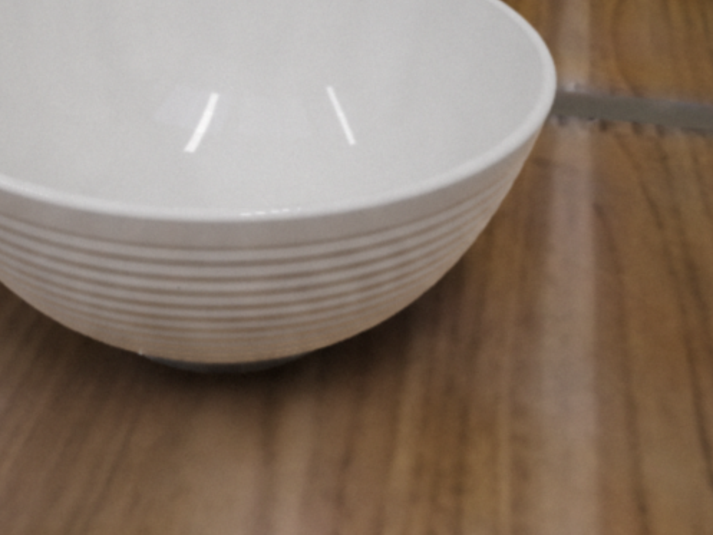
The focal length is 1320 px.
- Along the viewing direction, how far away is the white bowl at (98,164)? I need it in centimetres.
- approx. 32.7 cm
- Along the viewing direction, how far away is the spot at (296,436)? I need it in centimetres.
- approx. 27.7 cm
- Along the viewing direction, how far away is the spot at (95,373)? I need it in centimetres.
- approx. 29.2 cm
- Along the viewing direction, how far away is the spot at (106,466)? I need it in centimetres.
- approx. 26.7 cm
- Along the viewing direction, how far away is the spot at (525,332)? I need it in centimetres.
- approx. 31.2 cm
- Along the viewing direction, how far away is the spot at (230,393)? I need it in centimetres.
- approx. 28.8 cm
